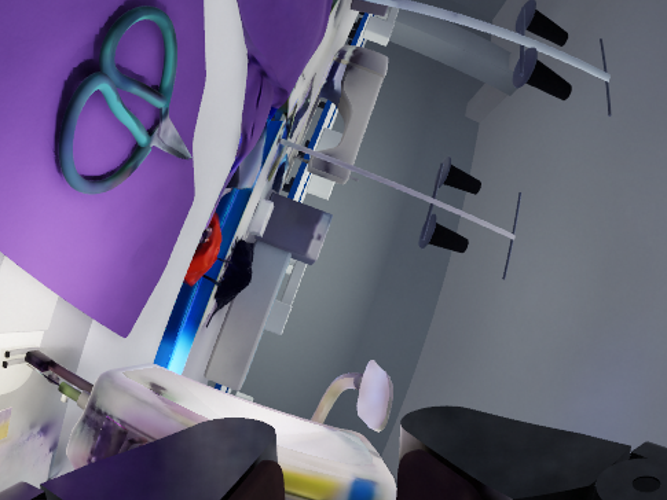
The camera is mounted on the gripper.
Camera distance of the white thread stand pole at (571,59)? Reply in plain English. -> 62.0 centimeters from the camera.
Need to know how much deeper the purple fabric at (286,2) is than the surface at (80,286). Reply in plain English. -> That's about 12.1 centimeters.
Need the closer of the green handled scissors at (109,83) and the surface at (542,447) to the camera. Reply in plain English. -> The surface at (542,447) is the nearer one.
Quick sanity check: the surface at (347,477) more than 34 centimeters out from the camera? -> No.
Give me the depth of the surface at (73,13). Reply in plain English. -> 10.8 centimeters from the camera.
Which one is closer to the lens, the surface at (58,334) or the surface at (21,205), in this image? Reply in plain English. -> The surface at (21,205), by the look of it.
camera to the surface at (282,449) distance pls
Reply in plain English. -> About 14.7 centimeters from the camera.
